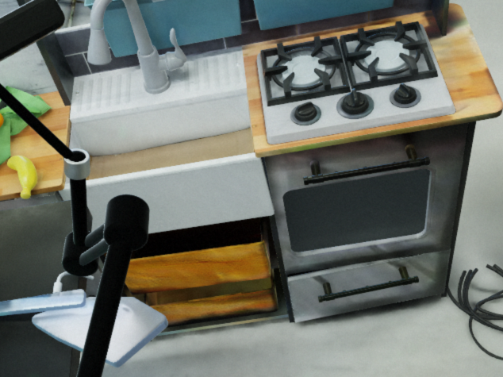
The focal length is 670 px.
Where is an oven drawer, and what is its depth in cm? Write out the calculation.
Position in the image: (333, 294)
Edge pixels: (291, 298), (447, 270)
Apparent span = sqrt((447 - 291)**2 + (298 - 270)**2) = 158 px
Actual span ~ 33.3 cm
Distance = focal length * actual span / apparent span = 670 * 33.3 / 158 = 141.2 cm
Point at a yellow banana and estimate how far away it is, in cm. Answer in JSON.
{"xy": [23, 169], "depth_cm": 109.9}
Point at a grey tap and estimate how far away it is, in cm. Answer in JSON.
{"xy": [101, 2], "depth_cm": 101.9}
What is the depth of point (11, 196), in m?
1.12
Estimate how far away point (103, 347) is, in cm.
60.2
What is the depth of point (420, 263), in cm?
137.6
